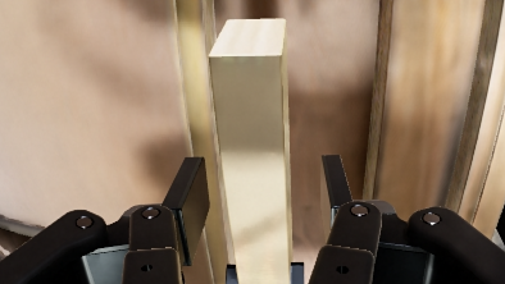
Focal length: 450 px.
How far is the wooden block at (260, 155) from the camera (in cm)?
15.0
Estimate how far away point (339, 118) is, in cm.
29.9
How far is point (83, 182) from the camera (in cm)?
27.5
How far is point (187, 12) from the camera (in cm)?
22.7
